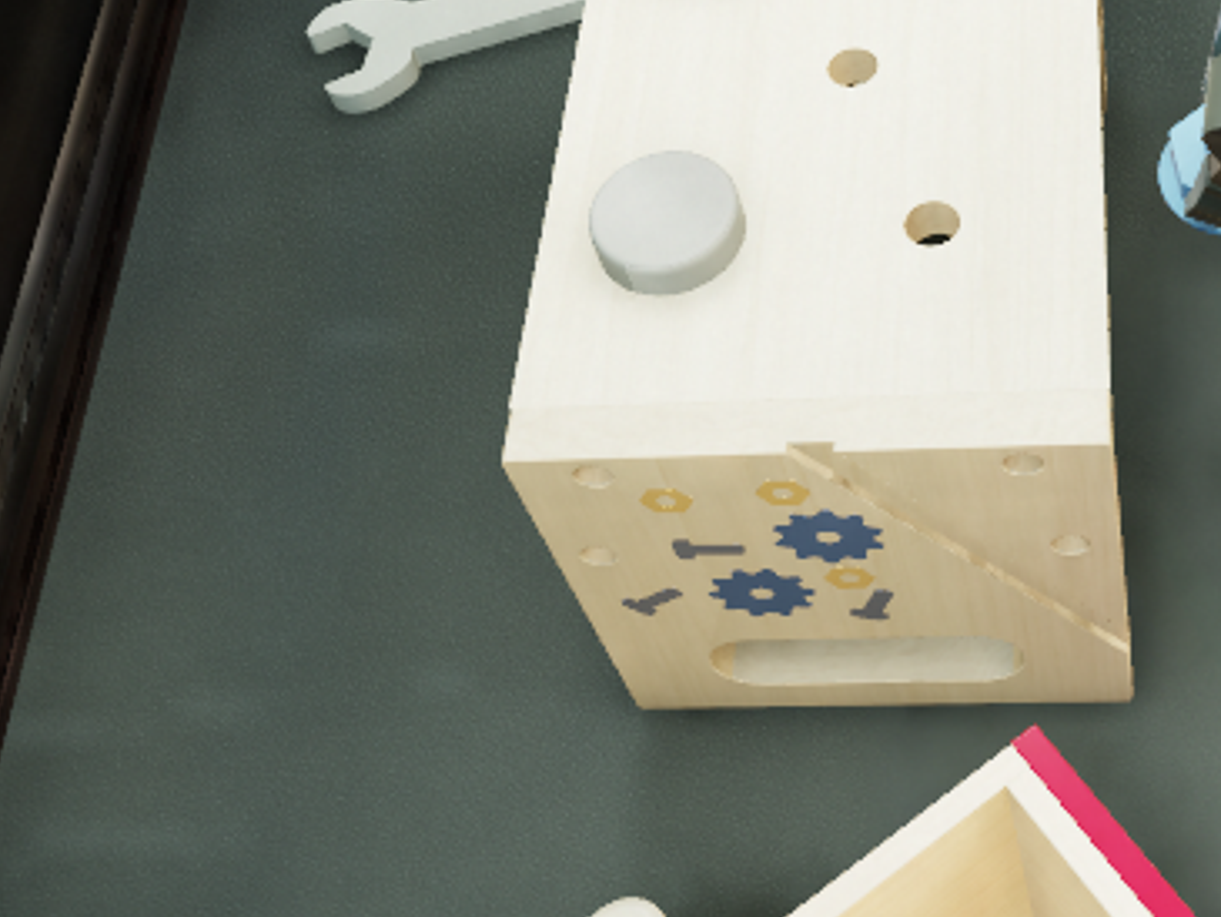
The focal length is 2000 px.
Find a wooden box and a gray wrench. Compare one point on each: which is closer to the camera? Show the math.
Wooden box: pixel (858, 550), depth ~ 43.9 cm
Gray wrench: pixel (459, 11), depth ~ 67.0 cm
Compare the depths: 43.9 < 67.0
Closer: wooden box
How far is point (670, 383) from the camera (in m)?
0.421
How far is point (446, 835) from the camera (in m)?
0.499
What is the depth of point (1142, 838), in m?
0.478
